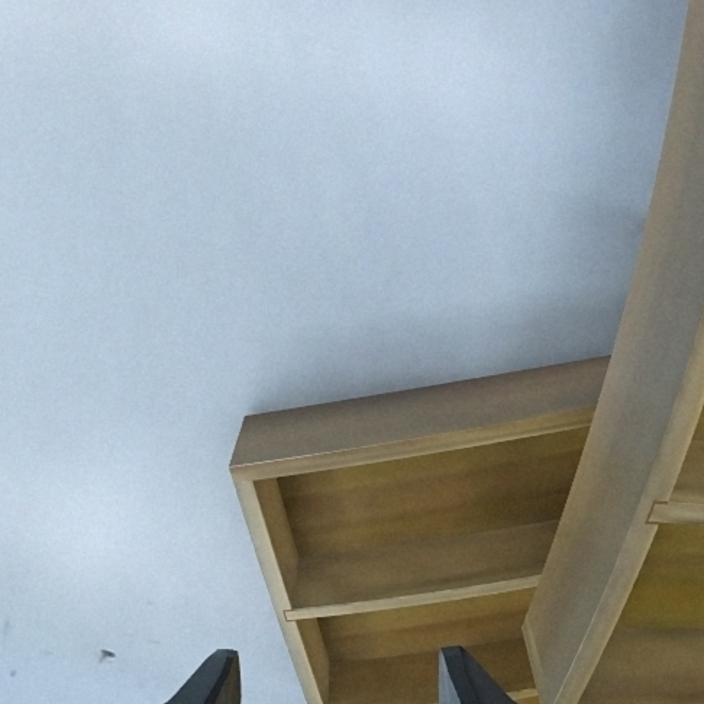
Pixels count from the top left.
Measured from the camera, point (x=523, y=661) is 30.5 cm away.
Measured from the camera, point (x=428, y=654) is 32.2 cm away.
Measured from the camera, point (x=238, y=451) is 25.5 cm away.
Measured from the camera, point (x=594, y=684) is 18.0 cm away.
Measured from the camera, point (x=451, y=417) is 24.9 cm away.
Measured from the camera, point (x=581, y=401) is 24.1 cm away.
